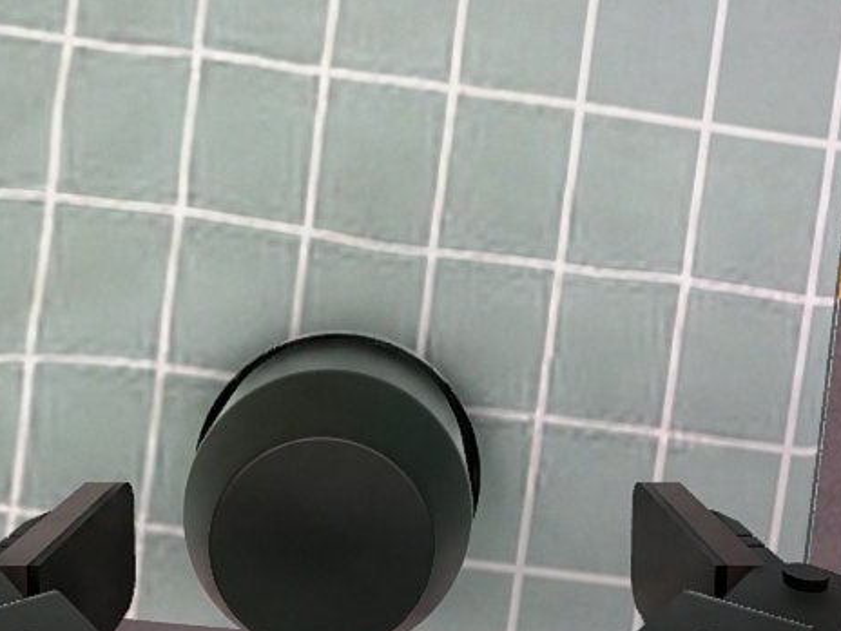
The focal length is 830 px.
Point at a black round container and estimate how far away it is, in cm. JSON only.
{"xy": [339, 481], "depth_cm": 18.4}
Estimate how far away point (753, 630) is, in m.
0.076
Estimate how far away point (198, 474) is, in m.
0.198
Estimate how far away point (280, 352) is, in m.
0.251
